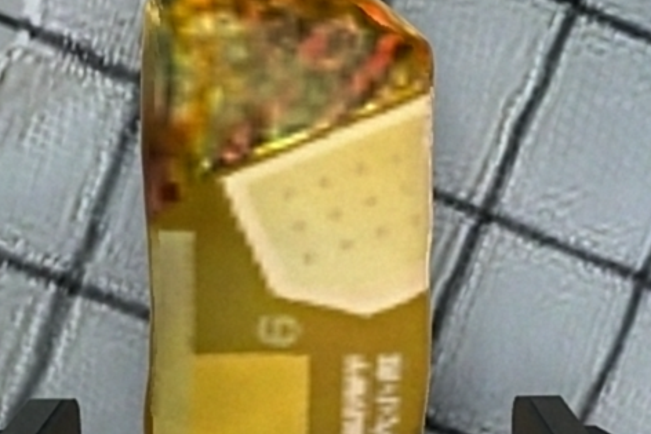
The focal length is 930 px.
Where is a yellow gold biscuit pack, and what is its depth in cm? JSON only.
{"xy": [283, 57], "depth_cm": 13.9}
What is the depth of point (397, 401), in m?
0.15
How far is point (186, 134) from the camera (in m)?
0.14
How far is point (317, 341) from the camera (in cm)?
14.7
